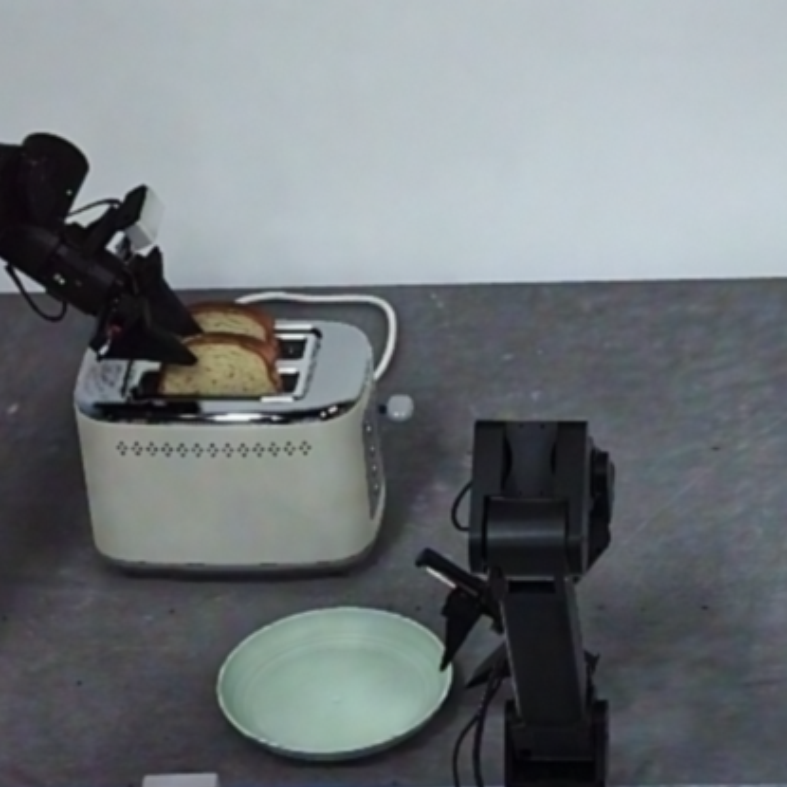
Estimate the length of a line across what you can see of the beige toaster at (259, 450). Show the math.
Physical size: about 25.7 cm
Opposite edges: (83, 467), (380, 439)
Size in pixels = sqrt((380 - 83)^2 + (467 - 439)^2) = 298 px
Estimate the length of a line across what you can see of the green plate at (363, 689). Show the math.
Physical size: about 19.5 cm
Opposite edges: (218, 683), (450, 683)
Size in pixels = 450 - 218 = 232 px
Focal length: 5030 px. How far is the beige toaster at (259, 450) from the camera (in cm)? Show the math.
Distance = focal length * physical size / size in pixels = 5030 * 25.7 / 298 = 433.8 cm
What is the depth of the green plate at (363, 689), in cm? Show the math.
Distance = focal length * physical size / size in pixels = 5030 * 19.5 / 232 = 422.8 cm
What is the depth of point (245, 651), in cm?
425.1
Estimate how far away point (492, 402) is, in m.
4.58
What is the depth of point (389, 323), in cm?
468.5
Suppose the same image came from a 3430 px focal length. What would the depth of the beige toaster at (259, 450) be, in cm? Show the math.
Distance = focal length * physical size / size in pixels = 3430 * 25.7 / 298 = 295.8 cm
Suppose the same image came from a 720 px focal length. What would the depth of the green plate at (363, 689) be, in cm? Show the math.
Distance = focal length * physical size / size in pixels = 720 * 19.5 / 232 = 60.5 cm
